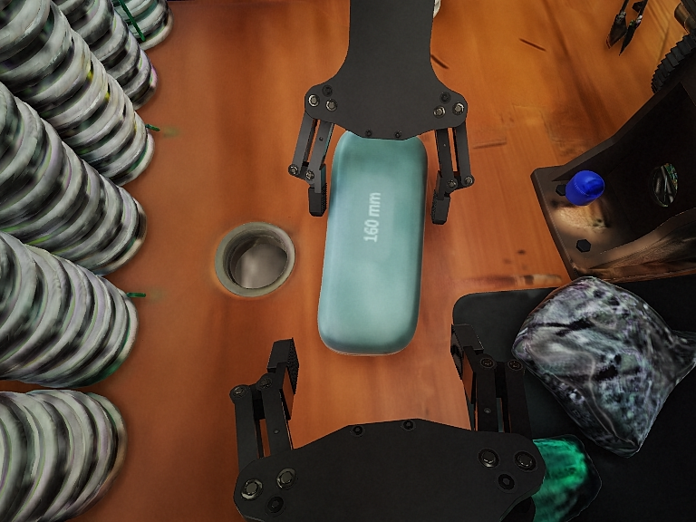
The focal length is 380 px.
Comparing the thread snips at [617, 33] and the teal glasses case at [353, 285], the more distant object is the thread snips.
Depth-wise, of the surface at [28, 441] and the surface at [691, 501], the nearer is the surface at [28, 441].
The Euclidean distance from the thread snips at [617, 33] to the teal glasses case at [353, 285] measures 0.341 m.
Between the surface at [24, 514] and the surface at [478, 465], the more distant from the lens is the surface at [24, 514].
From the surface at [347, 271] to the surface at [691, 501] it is 0.234 m.
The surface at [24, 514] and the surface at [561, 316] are 0.289 m apart.
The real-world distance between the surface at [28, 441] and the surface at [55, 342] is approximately 0.047 m.
